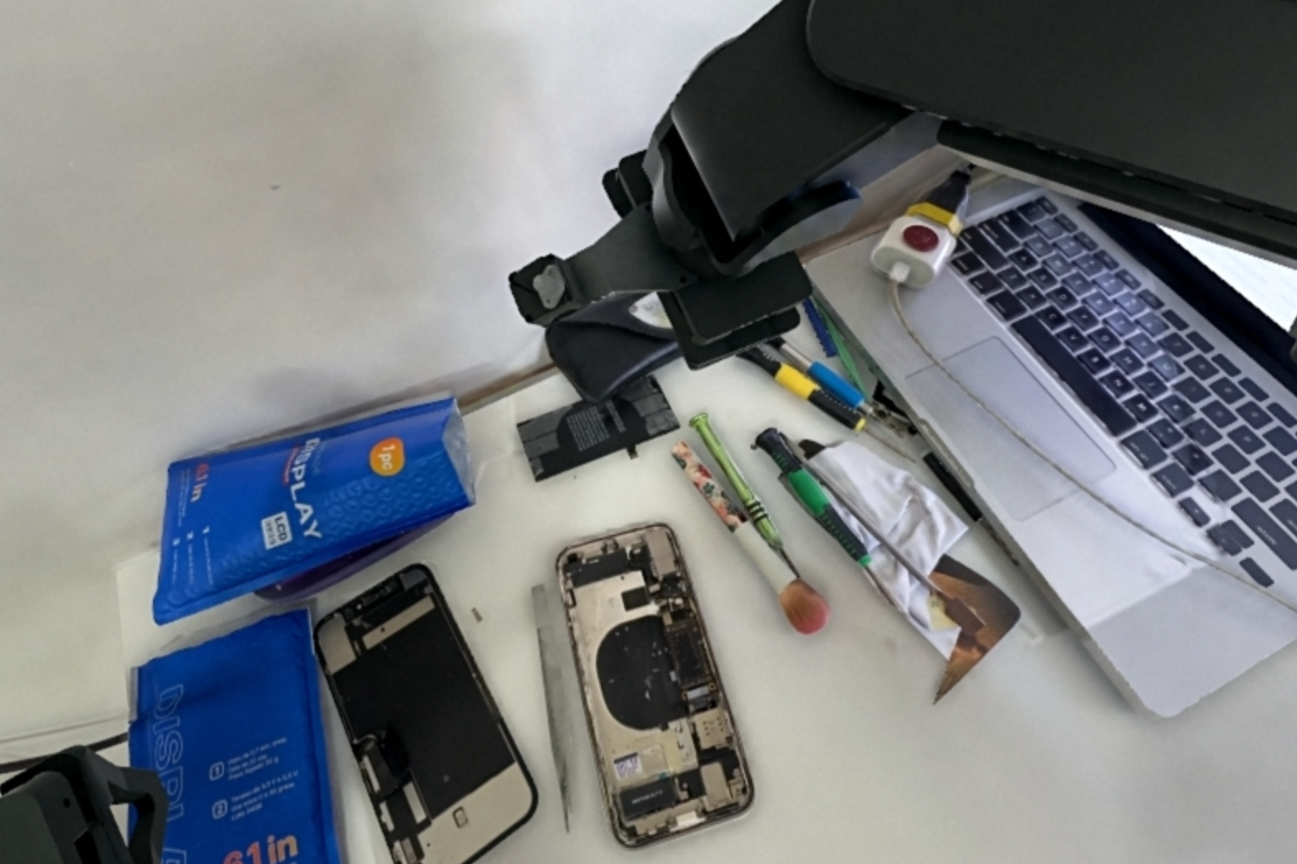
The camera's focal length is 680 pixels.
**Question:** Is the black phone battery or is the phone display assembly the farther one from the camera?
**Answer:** black phone battery

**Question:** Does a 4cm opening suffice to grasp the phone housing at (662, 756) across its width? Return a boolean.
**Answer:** False

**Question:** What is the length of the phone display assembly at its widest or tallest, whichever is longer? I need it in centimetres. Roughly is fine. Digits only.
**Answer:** 15

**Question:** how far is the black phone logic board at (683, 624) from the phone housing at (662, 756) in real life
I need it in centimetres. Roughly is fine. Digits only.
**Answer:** 6

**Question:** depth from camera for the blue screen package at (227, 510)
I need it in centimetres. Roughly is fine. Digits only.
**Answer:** 36

